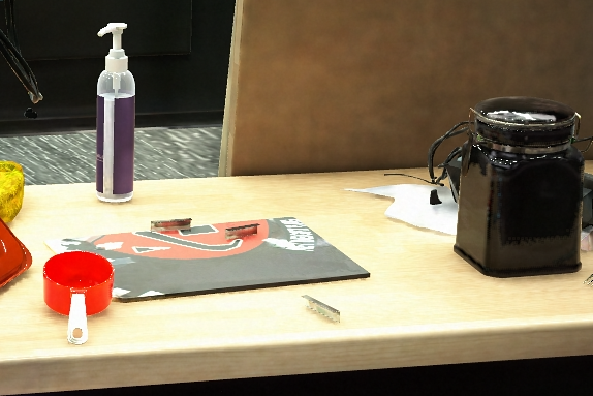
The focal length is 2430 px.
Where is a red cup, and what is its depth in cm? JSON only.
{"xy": [73, 275], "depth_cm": 253.5}
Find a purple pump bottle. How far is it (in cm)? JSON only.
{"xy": [122, 142], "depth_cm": 286.1}
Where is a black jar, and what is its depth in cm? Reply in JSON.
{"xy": [523, 158], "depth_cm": 261.3}
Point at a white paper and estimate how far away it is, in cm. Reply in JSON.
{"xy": [415, 203], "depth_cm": 288.5}
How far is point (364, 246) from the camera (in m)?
2.736
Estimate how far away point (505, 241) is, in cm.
262.6
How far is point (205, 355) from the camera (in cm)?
240.5
